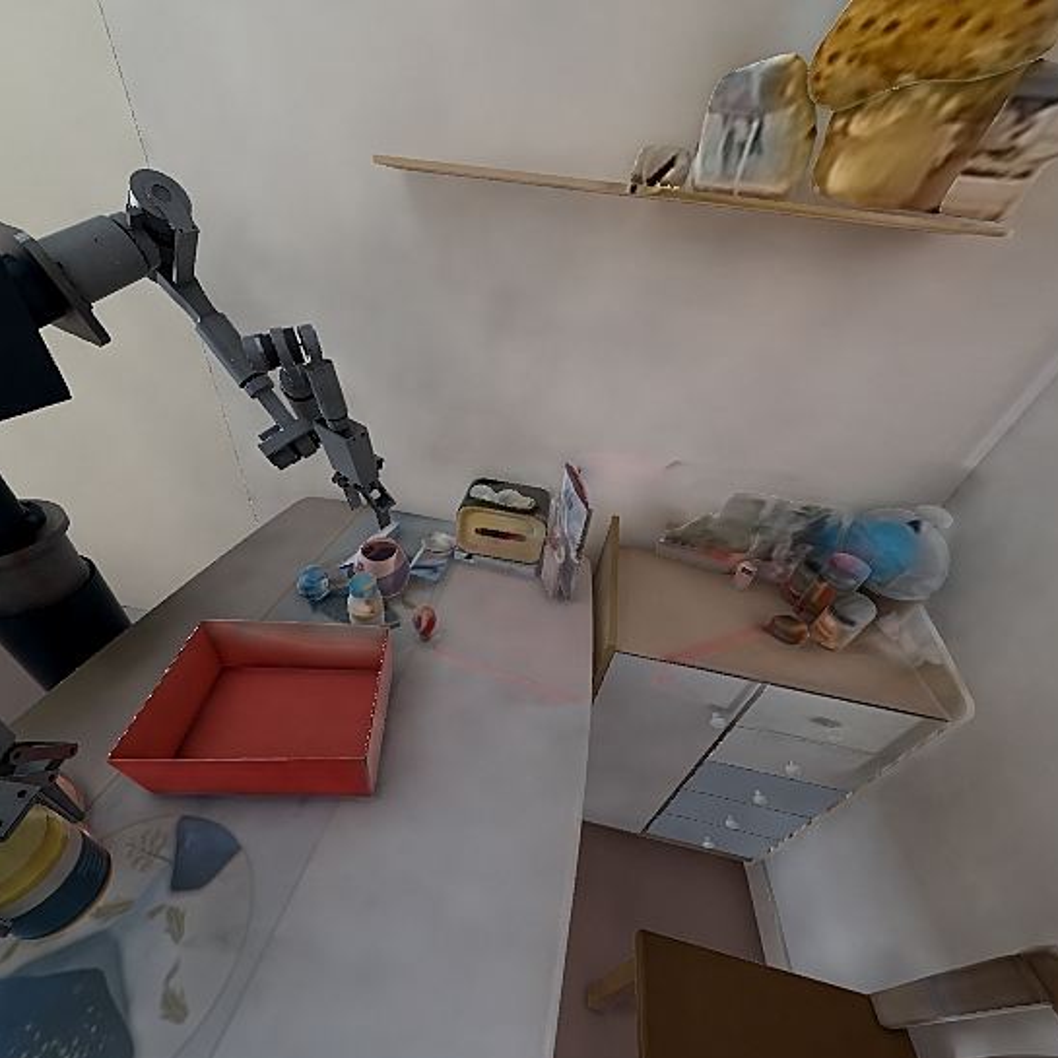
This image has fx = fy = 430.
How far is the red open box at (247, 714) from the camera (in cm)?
57.8
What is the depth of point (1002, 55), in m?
0.463
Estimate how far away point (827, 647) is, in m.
0.825
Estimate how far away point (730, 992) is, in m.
0.669
